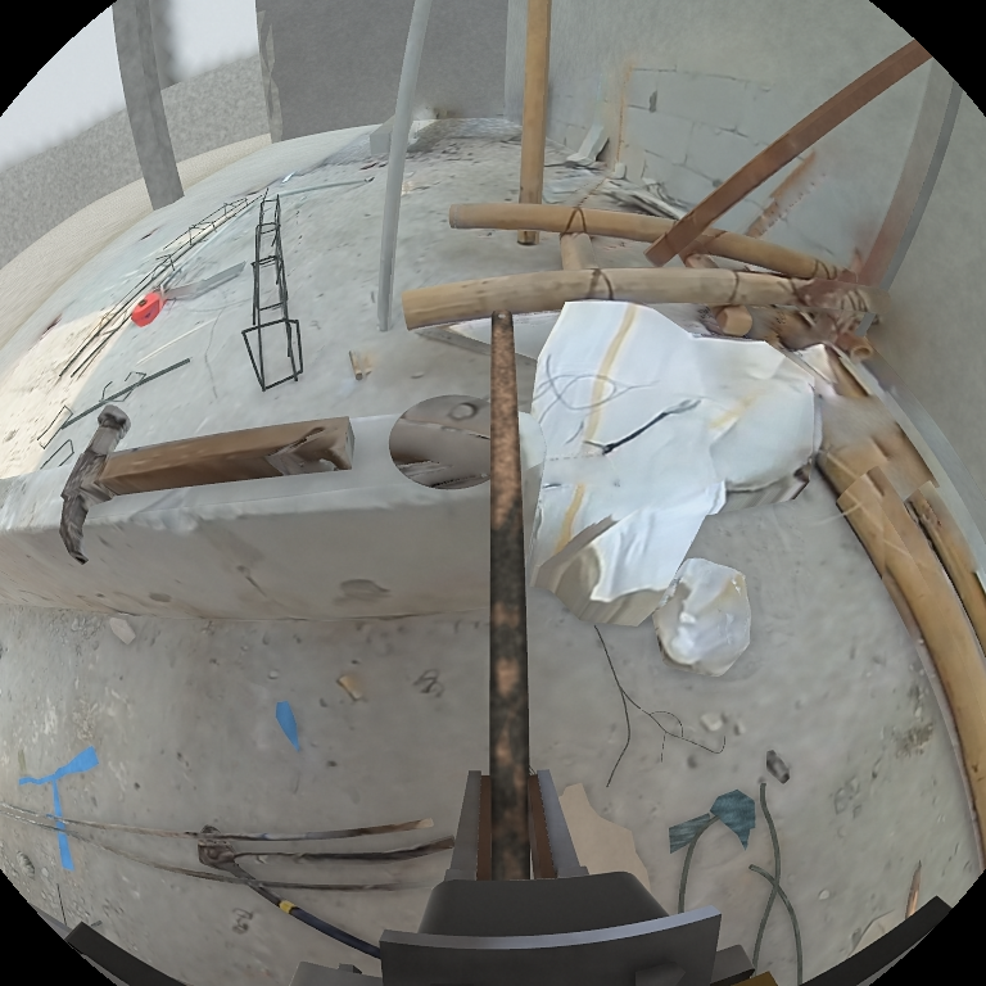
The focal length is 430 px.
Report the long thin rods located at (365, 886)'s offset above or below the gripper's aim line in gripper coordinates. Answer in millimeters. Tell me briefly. Move 217 mm down.
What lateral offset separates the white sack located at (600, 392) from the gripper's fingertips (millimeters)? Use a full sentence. With respect to the gripper tips, the lateral displacement of the white sack located at (600, 392) is 117 mm right.
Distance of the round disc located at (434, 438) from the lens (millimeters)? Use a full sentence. The depth of the round disc located at (434, 438) is 261 mm.
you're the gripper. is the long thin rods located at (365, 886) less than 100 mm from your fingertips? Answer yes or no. no
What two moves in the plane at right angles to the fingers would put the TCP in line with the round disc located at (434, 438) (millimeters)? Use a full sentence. The alignment correction needed for the round disc located at (434, 438) in the gripper's own frame is 41 mm left and 131 mm up.
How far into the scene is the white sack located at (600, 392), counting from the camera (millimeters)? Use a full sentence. The distance from the camera to the white sack located at (600, 392) is 465 mm.
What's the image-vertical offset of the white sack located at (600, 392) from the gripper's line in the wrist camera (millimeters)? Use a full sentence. Viewed through the wrist-mounted camera, the white sack located at (600, 392) is displaced vertically from the gripper's boresight by 219 mm up.
